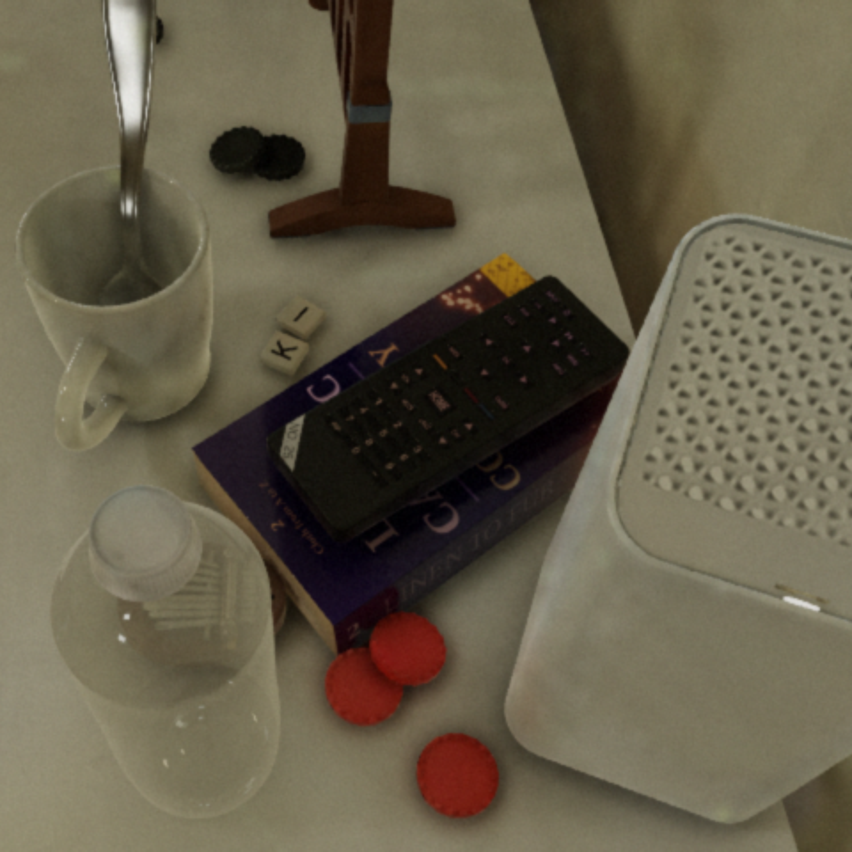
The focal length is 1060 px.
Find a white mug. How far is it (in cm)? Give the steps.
Location: (171, 327)
Edges: (95, 168), (152, 419)
Size in the image = √((152 - 95)² + (419 - 168)²) = 257 px
Real size ≈ 11.8 cm
Distance = focal length · real size / size in the image = 1060 · 11.8 / 257 = 48.7 cm
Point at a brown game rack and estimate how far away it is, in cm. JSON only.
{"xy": [384, 203], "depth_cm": 56.1}
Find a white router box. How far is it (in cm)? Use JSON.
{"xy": [799, 364], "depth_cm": 28.3}
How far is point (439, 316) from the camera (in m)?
0.513
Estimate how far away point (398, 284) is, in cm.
56.1
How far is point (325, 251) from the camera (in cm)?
57.3
